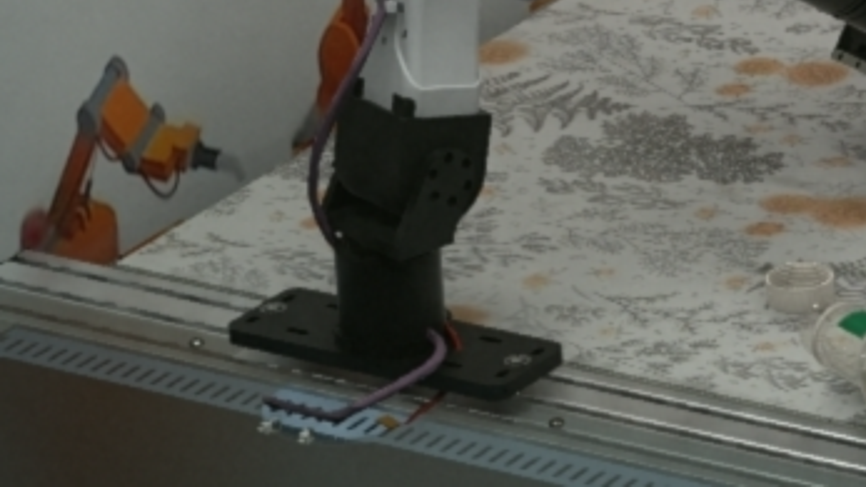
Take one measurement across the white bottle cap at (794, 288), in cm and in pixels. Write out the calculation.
Actual size ≈ 3.9 cm
Opposite edges: (766, 288), (832, 288)
Size in pixels = 832 − 766 = 66 px
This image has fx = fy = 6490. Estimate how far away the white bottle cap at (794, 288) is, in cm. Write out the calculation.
Distance = focal length × actual size ÷ size in pixels = 6490 × 3.9 ÷ 66 = 383.5 cm
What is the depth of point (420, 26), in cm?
371.5
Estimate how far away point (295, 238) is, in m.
3.986
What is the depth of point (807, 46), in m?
4.230
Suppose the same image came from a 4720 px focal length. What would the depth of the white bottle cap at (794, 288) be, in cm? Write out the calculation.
Distance = focal length × actual size ÷ size in pixels = 4720 × 3.9 ÷ 66 = 278.9 cm
